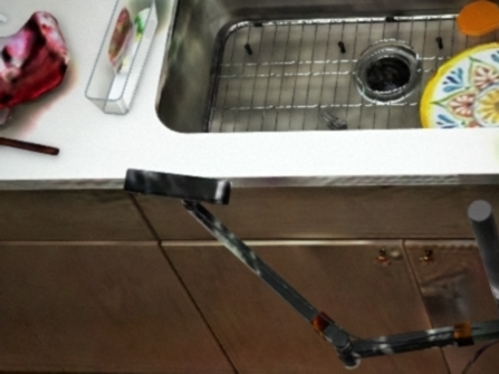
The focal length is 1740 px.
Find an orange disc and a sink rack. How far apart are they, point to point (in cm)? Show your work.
Orange disc: pixel (485, 10), depth: about 327.5 cm
Sink rack: pixel (342, 46), depth: about 333.8 cm
Offset across the image: about 27.5 cm
Depth offset = 333.8 - 327.5 = 6.3 cm
Distance = sqrt(offset across the image^2 + depth offset^2) = sqrt(27.5^2 + 6.3^2) = 28.2 cm
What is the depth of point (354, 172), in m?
2.918
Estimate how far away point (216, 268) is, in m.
3.294
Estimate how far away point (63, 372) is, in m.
3.895
